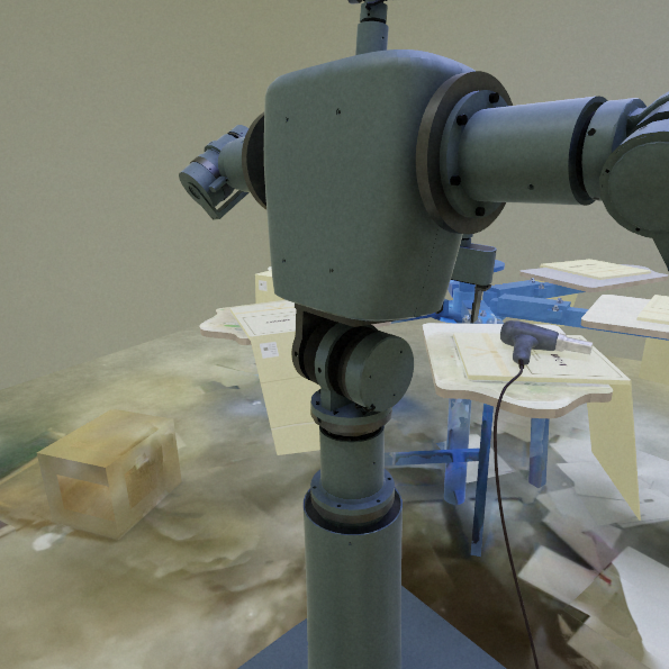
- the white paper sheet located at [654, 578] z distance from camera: 1719 millimetres
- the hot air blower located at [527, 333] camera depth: 1195 millimetres
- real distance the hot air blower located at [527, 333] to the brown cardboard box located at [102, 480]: 1614 millimetres
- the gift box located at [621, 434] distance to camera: 1150 millimetres
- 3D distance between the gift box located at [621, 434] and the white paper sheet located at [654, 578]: 947 millimetres
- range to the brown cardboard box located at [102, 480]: 1910 millimetres
